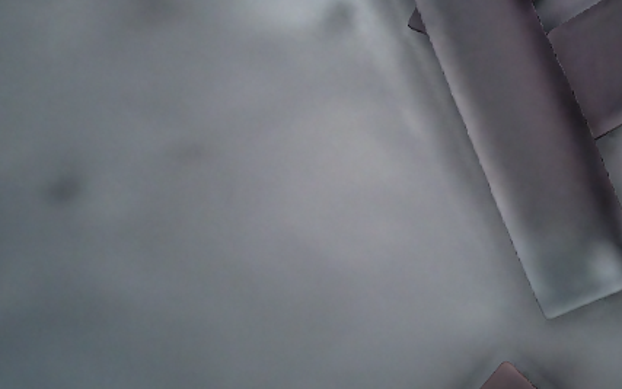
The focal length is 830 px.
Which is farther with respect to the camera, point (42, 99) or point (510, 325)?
point (42, 99)

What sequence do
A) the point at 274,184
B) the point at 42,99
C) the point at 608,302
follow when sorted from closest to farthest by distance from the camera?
the point at 608,302, the point at 274,184, the point at 42,99

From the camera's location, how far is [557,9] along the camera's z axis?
0.429 ft

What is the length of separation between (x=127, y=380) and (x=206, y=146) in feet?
0.137

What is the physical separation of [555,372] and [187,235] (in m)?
0.065

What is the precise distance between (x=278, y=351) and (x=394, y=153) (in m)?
0.037

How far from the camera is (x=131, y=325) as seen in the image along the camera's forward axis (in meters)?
0.144

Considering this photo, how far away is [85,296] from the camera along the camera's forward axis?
0.148 meters

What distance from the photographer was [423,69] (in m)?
0.136

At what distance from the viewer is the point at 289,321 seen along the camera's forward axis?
0.440ft

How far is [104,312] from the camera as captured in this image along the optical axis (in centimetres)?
14.6

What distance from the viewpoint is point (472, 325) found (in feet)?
0.406

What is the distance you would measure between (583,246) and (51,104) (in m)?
0.100

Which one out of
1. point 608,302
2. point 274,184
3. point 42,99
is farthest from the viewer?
point 42,99

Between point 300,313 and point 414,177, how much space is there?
2.9 cm

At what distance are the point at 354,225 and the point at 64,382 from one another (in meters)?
0.057

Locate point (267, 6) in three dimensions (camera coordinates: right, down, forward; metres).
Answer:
(-0.007, -0.033, 0.149)

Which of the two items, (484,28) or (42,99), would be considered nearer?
(484,28)

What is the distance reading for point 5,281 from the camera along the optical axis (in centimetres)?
15.4

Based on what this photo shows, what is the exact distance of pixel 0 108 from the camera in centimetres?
16.4

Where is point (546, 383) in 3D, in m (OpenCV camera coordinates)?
(0.035, 0.028, 0.118)

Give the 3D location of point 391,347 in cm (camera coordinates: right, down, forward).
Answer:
(1.2, 2.4, 12.7)
